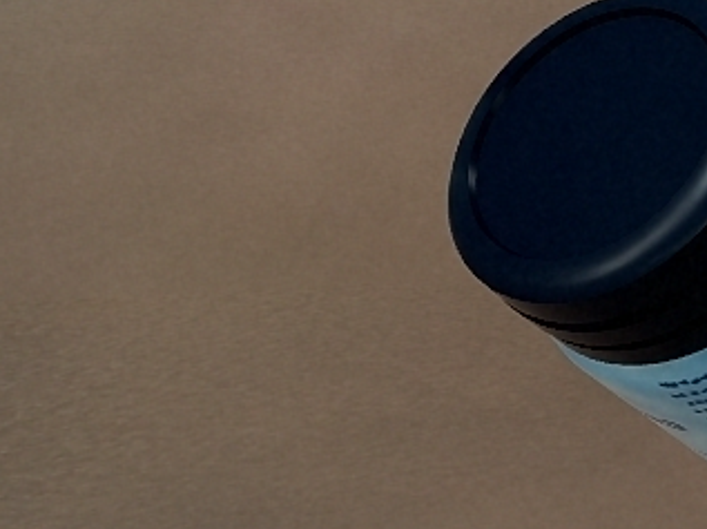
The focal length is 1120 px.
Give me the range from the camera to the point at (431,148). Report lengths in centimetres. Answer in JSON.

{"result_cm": 37.2}

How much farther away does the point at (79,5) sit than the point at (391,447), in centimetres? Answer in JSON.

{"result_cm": 15.5}

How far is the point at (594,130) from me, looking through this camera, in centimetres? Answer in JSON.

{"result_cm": 13.2}

